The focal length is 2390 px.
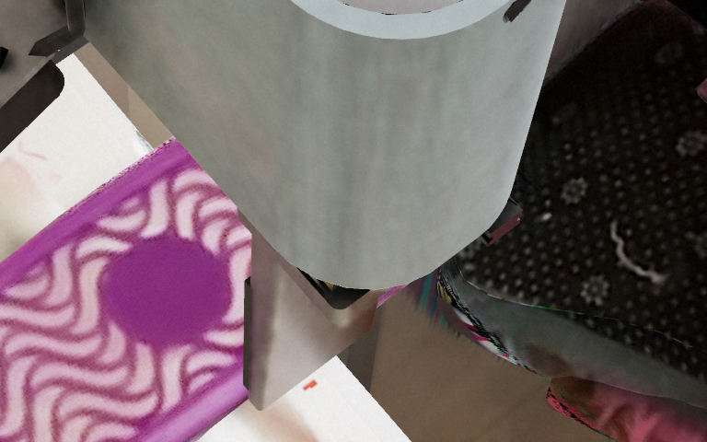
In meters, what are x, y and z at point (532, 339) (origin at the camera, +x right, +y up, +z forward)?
(0.057, -0.037, 0.755)

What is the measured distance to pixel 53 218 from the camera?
1.801 ft

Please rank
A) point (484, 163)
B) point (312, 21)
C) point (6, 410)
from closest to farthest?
point (312, 21) → point (484, 163) → point (6, 410)

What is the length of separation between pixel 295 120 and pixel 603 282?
0.41 meters

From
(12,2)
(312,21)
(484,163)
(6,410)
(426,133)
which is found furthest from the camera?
(6,410)

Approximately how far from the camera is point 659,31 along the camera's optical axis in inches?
31.13

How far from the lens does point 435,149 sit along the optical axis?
1.102 ft

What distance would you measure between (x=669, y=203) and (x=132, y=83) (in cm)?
37.5

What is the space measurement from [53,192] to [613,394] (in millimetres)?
256

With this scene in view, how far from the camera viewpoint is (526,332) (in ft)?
2.48

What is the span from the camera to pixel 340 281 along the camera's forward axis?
0.38 metres

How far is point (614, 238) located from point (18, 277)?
0.837ft

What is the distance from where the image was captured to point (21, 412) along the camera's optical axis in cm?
52.3

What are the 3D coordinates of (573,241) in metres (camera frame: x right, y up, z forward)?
(0.069, -0.006, 0.749)

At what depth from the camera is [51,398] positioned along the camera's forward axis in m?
0.53

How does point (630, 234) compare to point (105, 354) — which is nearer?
point (105, 354)

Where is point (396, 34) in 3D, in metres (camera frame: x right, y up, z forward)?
(0.005, 0.024, 0.304)

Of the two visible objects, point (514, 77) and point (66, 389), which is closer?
point (514, 77)

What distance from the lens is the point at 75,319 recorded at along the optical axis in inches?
21.05

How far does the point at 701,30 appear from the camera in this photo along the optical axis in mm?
791

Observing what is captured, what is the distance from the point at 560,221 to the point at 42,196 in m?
0.25

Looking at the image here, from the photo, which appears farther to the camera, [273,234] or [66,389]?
[66,389]

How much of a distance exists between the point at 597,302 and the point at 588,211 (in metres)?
0.04
